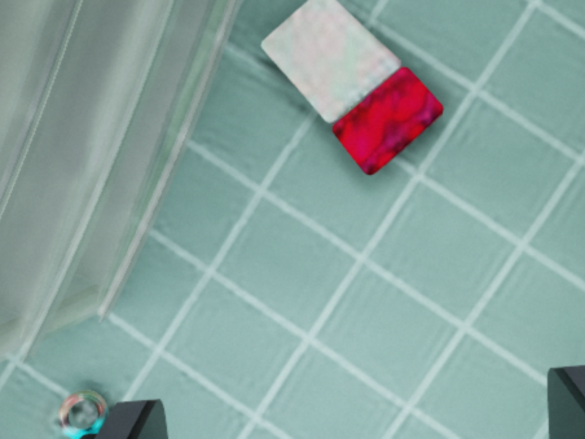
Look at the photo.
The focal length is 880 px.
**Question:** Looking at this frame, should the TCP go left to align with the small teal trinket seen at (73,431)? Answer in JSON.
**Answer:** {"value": true}

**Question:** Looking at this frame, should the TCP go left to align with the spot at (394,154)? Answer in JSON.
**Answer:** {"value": false}

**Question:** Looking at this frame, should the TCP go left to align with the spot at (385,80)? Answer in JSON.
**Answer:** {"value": false}

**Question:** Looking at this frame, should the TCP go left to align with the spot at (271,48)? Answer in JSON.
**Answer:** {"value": true}

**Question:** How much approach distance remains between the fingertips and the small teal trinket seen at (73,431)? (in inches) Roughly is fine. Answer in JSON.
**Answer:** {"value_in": 8}

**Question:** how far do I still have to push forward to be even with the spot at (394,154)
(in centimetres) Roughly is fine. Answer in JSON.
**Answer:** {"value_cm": 19}

